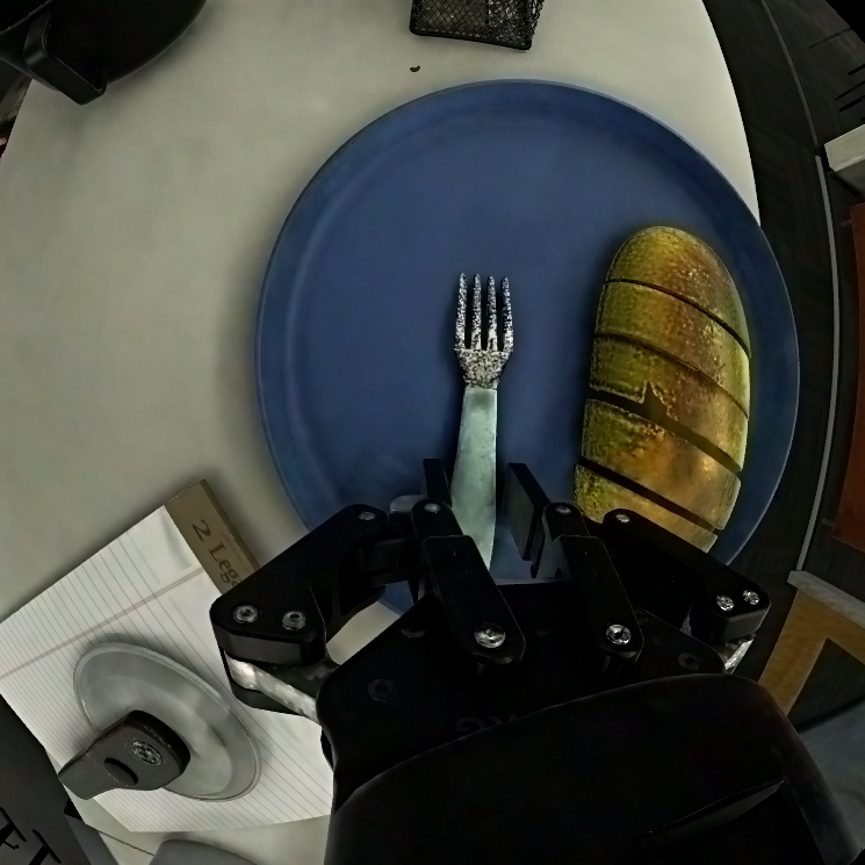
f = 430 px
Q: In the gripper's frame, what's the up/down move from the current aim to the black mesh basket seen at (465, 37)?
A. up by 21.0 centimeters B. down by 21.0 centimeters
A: A.
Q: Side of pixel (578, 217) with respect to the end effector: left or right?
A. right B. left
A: A.
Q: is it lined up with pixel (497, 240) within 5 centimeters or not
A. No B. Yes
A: A.
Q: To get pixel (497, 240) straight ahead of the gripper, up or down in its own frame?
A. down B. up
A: B.
